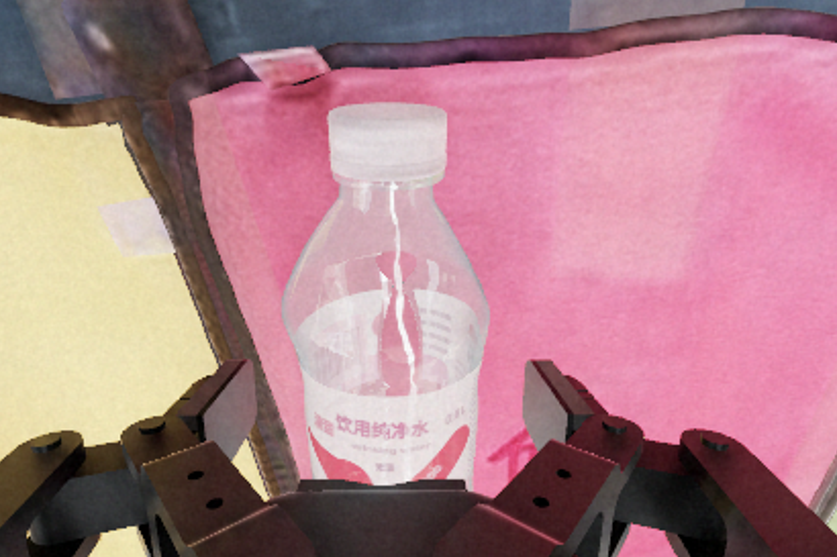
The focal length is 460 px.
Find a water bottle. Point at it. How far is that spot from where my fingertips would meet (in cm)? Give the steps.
Where the fingertips would meet: at (389, 380), depth ≈ 15.3 cm
Water bottle: at (376, 307), depth ≈ 12.5 cm
Ahead = object depth - fingertip depth = 12.5 - 15.3 = -2.8 cm
Right of the fingertips ≈ -0.3 cm
Down from the fingertips ≈ -2.5 cm
Total distance = sqrt(ahead^2 + right^2 + down^2) = sqrt((-2.8)^2 + (-0.3)^2 + (-2.5)^2) = 3.8 cm
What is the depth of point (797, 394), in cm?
22.2
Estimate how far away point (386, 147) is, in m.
0.114
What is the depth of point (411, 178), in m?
0.119
